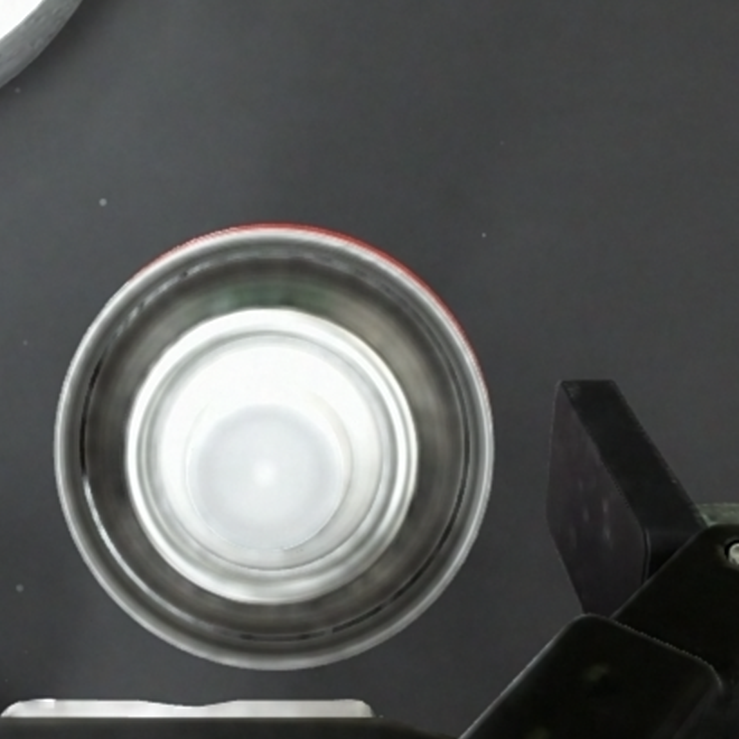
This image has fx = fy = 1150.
Point 645,284 or point 179,479: which one is farther away from the camera? Use a full sentence.
Answer:
In terms of distance to the camera, between point 645,284 and point 179,479 the larger belongs to point 645,284.
Point 84,434 or point 530,588: which one is farther away from the camera? Use a full sentence.
Answer:
In terms of distance to the camera, between point 84,434 and point 530,588 the larger belongs to point 530,588.
Estimate how far from the lens point 91,270 is. Tell me briefly.
Answer:
The z-distance from the camera to point 91,270 is 27.0 cm.
Tell me the distance between the camera and point 351,62. Tell me briefly.
Answer:
Measured from the camera, point 351,62 is 27.2 cm away.
Quick check: how far is point 351,62 from point 179,479? Use a full sentence.
Answer:
Measured point to point, point 351,62 and point 179,479 are 17.7 cm apart.
Can you tell how far point 654,338 is from the camera? Use a full sentence.
Answer:
The estimated depth of point 654,338 from the camera is 27.8 cm.
